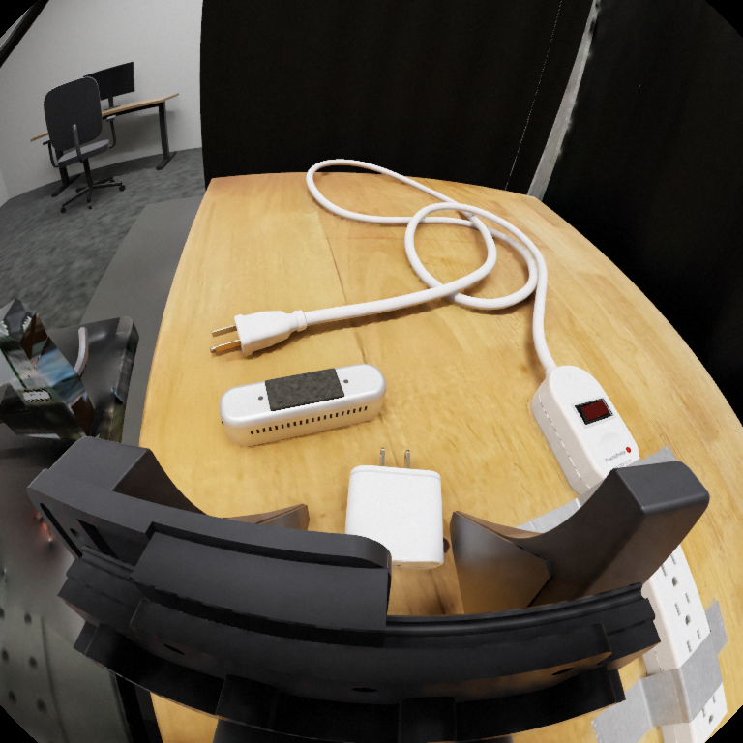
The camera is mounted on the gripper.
Depth estimate for the white rounded bar, please. (Unit: cm)
Estimated at 15.9 cm.
The white charger or the white power cord, farther from camera?
The white power cord sits farther back.
Judging by the image, how wide do you think the white rounded bar is (cm)?
About 3.3 cm.
Tell me the actual length of the white rounded bar. (Unit: cm)
I'd put the white rounded bar at 8.6 cm.
